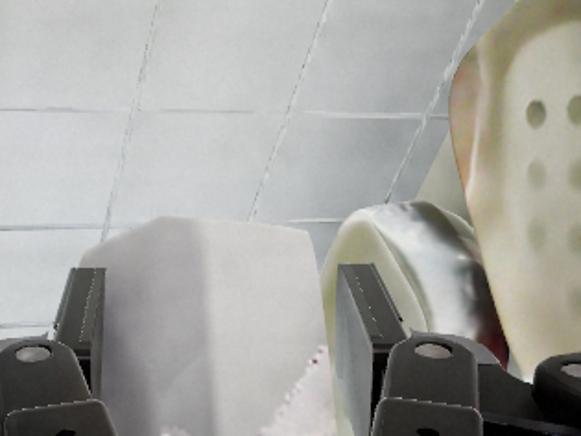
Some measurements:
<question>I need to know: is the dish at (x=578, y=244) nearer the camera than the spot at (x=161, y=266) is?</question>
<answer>no</answer>
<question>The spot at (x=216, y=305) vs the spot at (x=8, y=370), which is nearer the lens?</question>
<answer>the spot at (x=8, y=370)</answer>
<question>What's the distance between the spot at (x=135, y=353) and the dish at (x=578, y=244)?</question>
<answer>7.0 inches</answer>
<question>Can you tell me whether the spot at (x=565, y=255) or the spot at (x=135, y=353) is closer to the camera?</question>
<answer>the spot at (x=135, y=353)</answer>
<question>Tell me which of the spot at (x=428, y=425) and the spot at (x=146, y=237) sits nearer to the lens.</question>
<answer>the spot at (x=428, y=425)</answer>
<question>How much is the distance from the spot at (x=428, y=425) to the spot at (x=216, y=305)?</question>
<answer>2.5 inches</answer>
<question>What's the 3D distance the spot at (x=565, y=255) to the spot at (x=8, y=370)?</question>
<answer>8.5 inches</answer>
